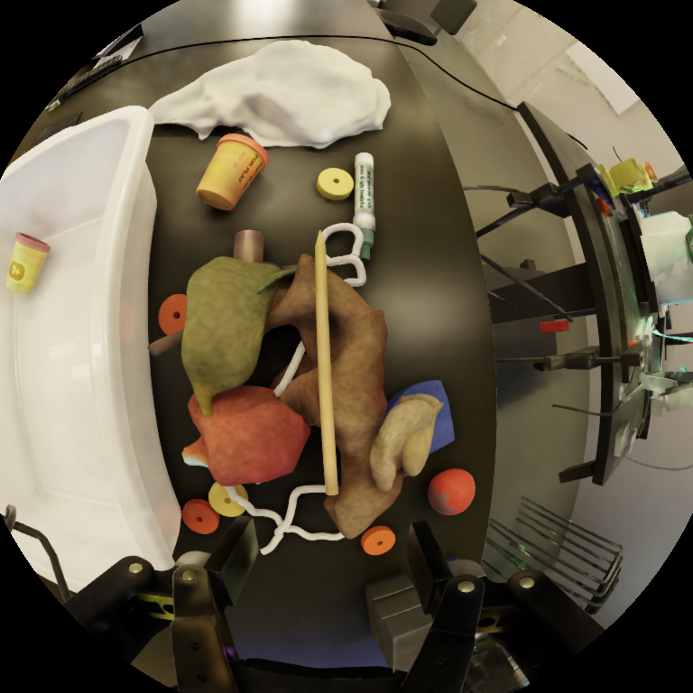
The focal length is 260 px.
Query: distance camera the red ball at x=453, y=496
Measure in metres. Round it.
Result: 0.20 metres
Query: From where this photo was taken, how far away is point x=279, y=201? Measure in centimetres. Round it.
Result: 22 centimetres
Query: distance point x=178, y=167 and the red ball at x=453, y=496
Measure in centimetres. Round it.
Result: 42 centimetres
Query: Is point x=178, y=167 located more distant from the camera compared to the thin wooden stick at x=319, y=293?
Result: yes
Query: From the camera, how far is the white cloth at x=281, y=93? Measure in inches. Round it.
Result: 7 inches
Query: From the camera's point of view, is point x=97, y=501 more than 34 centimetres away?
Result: no
